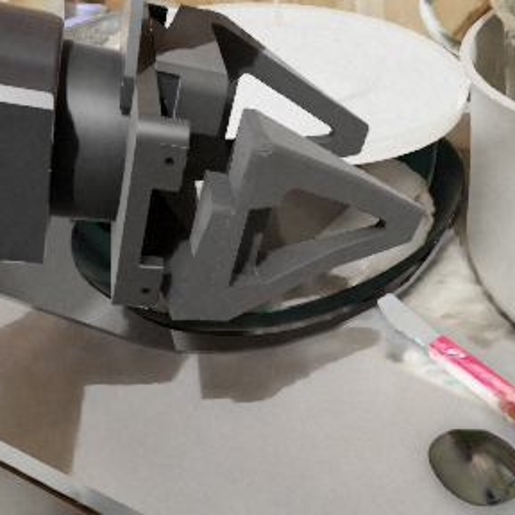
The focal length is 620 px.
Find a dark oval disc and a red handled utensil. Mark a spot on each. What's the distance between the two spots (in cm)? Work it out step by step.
Dark oval disc: pixel (476, 471), depth ~ 30.3 cm
Red handled utensil: pixel (456, 363), depth ~ 35.7 cm
Difference across the image ~ 4.3 cm
Depth difference = 35.7 - 30.3 = 5.4 cm
Total distance = sqrt(difference across the image**2 + depth difference**2) = sqrt(4.3**2 + 5.4**2) = 6.9 cm
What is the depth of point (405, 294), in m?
0.432
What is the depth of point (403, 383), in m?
0.368
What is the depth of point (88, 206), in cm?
19.3
